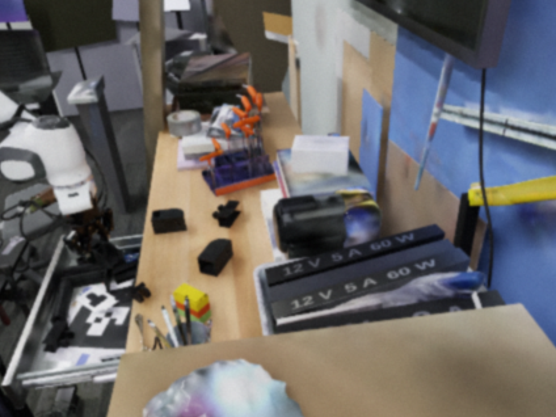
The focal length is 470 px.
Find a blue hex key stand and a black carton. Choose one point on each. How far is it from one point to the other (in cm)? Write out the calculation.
Blue hex key stand: pixel (231, 169), depth ≈ 131.8 cm
Black carton: pixel (377, 248), depth ≈ 79.8 cm
Offset in the image plane ≈ 34.5 cm
Depth offset = 131.8 − 79.8 = 52.0 cm
Distance = √(offset in the image plane² + depth offset²) = √(34.5² + 52.0²) = 62.4 cm
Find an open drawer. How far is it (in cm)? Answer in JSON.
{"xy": [26, 357], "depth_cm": 113.1}
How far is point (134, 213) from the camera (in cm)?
304.1
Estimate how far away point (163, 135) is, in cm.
169.0
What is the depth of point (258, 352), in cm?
46.2
